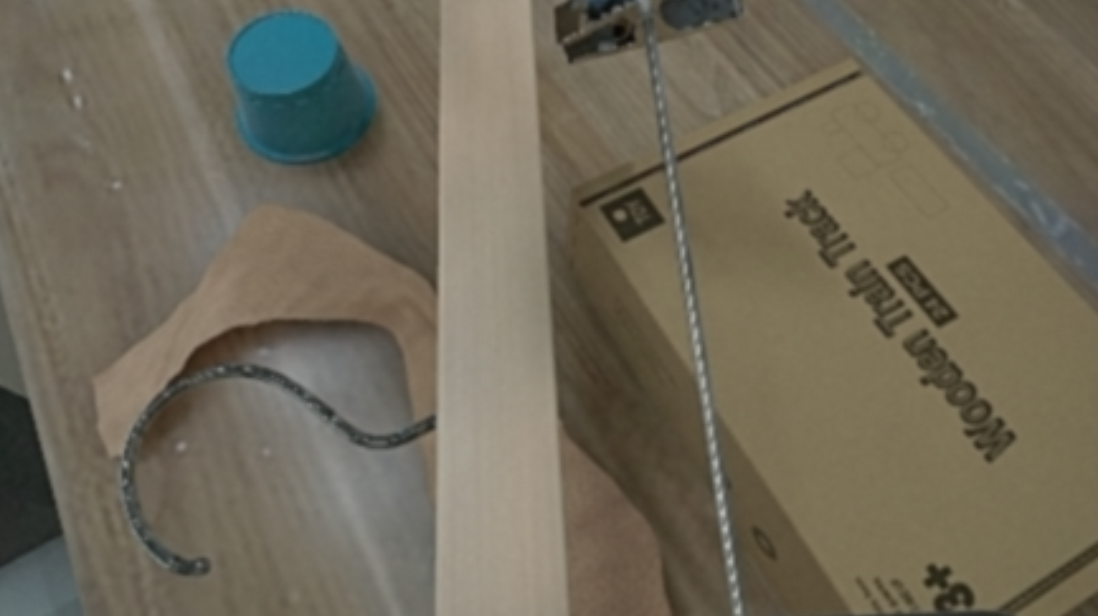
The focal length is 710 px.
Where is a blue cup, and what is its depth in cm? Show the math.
Position in the image: (280, 82)
Edges: (289, 10), (314, 161)
Apparent size = sqrt((314 - 289)**2 + (161 - 10)**2) = 153 px
True size ~ 7.6 cm
Distance = focal length * true size / apparent size = 710 * 7.6 / 153 = 35.3 cm
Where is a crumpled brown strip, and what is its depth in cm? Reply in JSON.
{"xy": [313, 280], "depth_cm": 32.5}
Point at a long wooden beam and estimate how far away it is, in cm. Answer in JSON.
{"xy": [493, 224], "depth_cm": 17.8}
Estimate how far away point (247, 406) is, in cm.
31.8
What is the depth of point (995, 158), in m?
0.365
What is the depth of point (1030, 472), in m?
0.238
